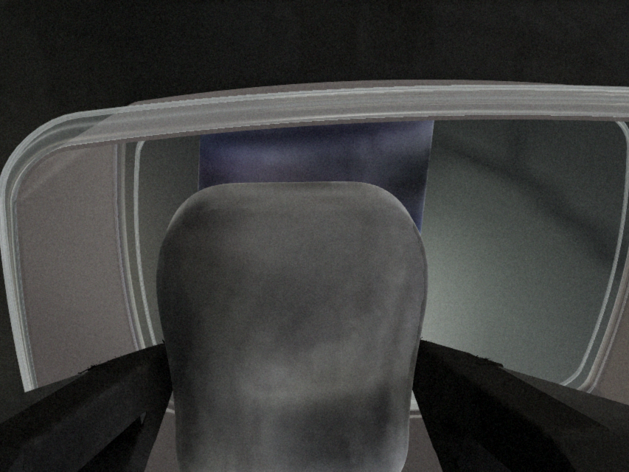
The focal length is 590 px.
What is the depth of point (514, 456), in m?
0.094
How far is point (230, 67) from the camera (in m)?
0.194
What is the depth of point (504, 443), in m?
0.098
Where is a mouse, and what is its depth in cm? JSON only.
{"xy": [273, 375], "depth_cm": 12.2}
